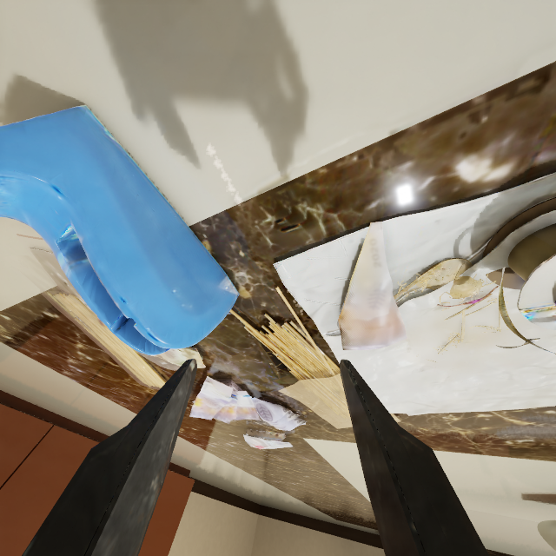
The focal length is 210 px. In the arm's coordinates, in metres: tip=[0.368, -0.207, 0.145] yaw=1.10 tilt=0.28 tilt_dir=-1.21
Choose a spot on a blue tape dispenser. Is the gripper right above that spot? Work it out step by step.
Blue tape dispenser: pixel (49, 155)
Where the gripper would land: (301, 224)
Gap right in the image ≈ -0.152 m
Gap up in the image ≈ 0.055 m
Image right, in the arm's axes = (cos(yaw), sin(yaw)) = (cos(1.10), sin(1.10)) = (0.454, 0.891)
Image up, in the arm's axes = (-sin(yaw), cos(yaw)) = (-0.891, 0.454)
Move = gap right · image right + gap up · image up = -0.152 · (0.454, 0.891) + 0.055 · (-0.891, 0.454) = (-0.118, -0.110) m
Target = tip + move = (0.368, -0.207) + (-0.118, -0.110) = (0.250, -0.317) m
Length of the move = √((-0.118)² + (-0.110)²) = 0.161 m
Lined up (within 0.02 m)? 0.161 ≥ 0.02, so no
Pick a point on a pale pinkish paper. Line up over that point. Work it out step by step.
Pale pinkish paper: pixel (367, 287)
Where the gripper would land: (301, 224)
Gap right in the image ≈ 0.062 m
Gap up in the image ≈ -0.039 m
Image right, in the arm's axes = (cos(yaw), sin(yaw)) = (cos(1.10), sin(1.10)) = (0.454, 0.891)
Image up, in the arm's axes = (-sin(yaw), cos(yaw)) = (-0.891, 0.454)
Move = gap right · image right + gap up · image up = 0.062 · (0.454, 0.891) + (-0.039) · (-0.891, 0.454) = (0.063, 0.038) m
Target = tip + move = (0.368, -0.207) + (0.063, 0.038) = (0.431, -0.169) m
Length of the move = √(0.063² + 0.038²) = 0.074 m
Already lined up (within 0.02 m)? 0.074 ≥ 0.02, so no
